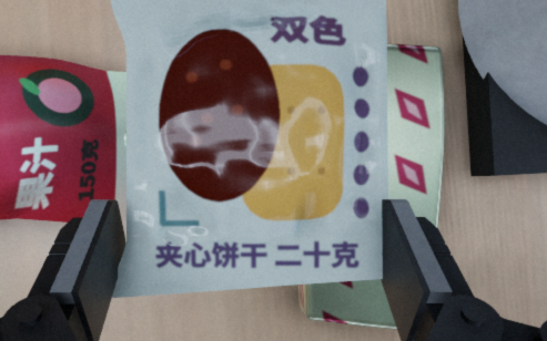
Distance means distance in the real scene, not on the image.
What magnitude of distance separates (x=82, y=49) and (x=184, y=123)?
0.151 metres

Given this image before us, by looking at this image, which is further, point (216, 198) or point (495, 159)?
point (495, 159)

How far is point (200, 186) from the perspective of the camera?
0.413 feet

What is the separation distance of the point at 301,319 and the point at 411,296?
143mm

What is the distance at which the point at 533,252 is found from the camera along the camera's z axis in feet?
0.825

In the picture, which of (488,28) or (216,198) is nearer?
(216,198)

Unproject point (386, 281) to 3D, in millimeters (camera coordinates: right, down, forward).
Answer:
(32, 32, 130)

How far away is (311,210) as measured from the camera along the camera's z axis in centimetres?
13.2

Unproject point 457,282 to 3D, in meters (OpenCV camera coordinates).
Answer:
(0.045, 0.028, 0.112)

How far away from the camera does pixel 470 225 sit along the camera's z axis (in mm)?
250

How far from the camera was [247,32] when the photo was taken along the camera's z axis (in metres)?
0.127

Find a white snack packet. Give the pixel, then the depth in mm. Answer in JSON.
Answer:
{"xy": [205, 54], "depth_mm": 126}

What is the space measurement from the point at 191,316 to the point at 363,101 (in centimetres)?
16.3

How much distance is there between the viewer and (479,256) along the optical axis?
0.819 feet

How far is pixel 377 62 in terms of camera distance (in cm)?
13.4

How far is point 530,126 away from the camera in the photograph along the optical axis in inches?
8.94

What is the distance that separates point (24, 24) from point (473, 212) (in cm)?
26.8

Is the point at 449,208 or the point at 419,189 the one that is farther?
the point at 449,208
